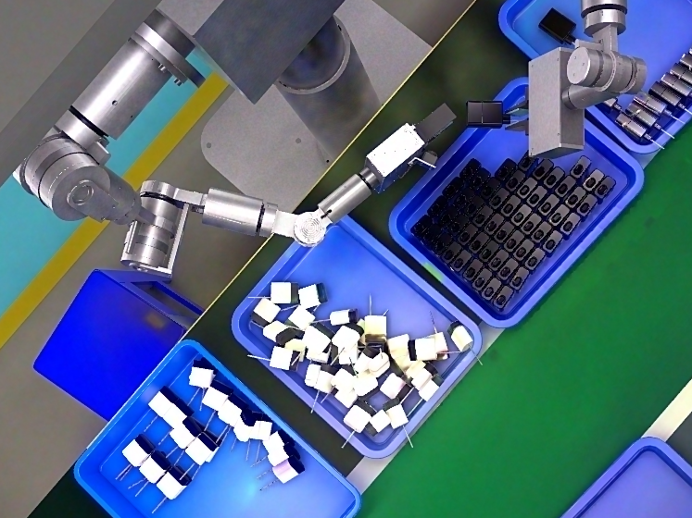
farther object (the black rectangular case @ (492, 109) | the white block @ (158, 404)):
The white block
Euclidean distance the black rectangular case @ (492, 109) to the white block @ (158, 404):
0.84 m
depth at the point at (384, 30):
2.35 m
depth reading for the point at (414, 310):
1.89 m
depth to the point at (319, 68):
1.66 m
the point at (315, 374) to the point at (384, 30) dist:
0.90 m
